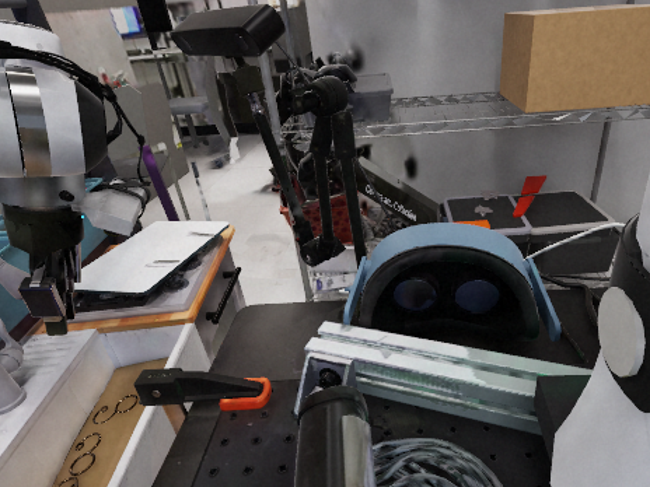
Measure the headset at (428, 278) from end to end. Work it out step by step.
Real size ≈ 17.5 cm
Endpoints: (356, 274), (543, 285)
Apparent size = √((543 - 356)² + (285 - 274)²) = 187 px
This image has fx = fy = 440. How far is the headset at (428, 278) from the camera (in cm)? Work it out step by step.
Depth = focal length · real size / apparent size = 440 · 17.5 / 187 = 41.2 cm
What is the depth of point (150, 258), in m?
0.88
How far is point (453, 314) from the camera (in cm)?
45.8
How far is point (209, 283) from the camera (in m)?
0.88
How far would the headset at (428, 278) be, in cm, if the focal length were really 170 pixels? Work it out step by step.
Depth = focal length · real size / apparent size = 170 · 17.5 / 187 = 15.9 cm
